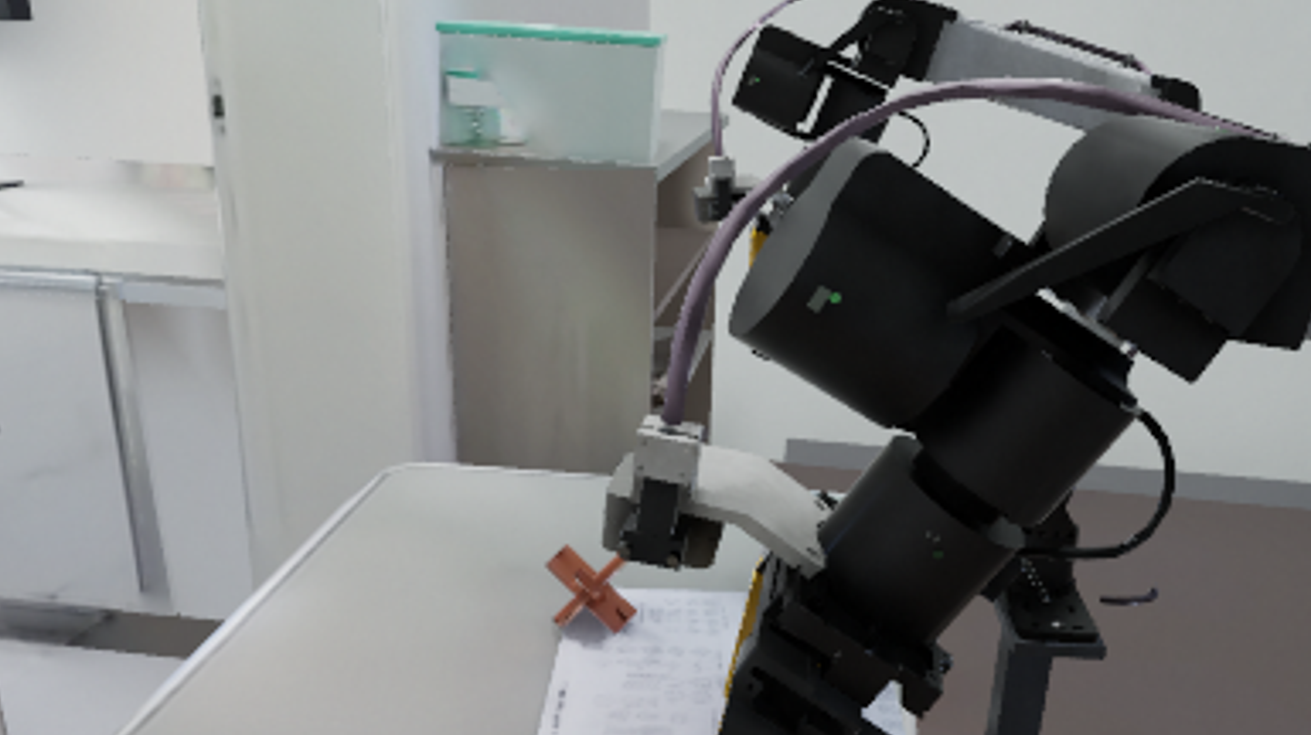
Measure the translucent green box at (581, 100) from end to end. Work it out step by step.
Physical size ≈ 30.3 cm
Endpoints: (439, 91), (659, 105)
Size in the image = √((659 − 439)² + (105 − 91)²) = 220 px
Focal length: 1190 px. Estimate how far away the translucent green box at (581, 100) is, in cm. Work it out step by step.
Depth = focal length × physical size ÷ size in the image = 1190 × 30.3 ÷ 220 = 163.9 cm
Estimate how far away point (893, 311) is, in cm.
34.4
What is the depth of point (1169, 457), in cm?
40.9
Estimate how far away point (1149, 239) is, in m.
0.323
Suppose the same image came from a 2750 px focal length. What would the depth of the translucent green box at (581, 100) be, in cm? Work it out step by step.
Depth = focal length × physical size ÷ size in the image = 2750 × 30.3 ÷ 220 = 378.8 cm
